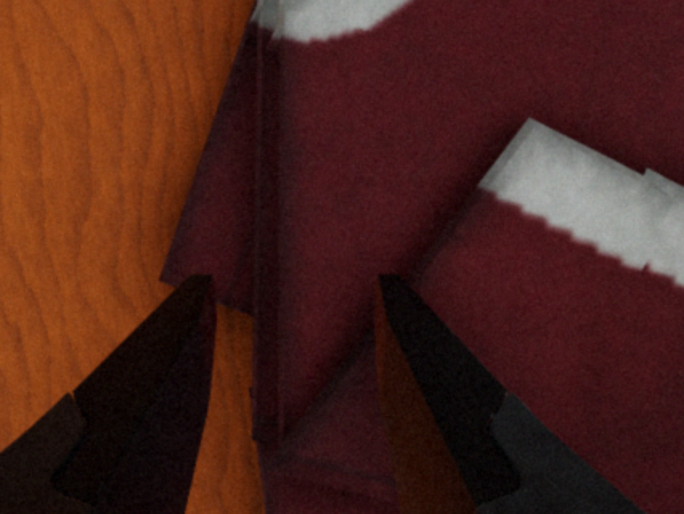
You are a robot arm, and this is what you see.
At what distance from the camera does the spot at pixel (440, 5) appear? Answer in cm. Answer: Around 11.6 centimeters
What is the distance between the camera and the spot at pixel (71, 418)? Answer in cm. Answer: Around 7.5 centimeters
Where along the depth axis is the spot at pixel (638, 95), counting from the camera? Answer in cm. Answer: Around 12.0 centimeters
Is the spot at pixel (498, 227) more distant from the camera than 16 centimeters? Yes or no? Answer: No
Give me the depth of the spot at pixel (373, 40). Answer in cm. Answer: Around 11.8 centimeters
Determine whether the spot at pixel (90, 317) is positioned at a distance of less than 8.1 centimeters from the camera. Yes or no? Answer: No
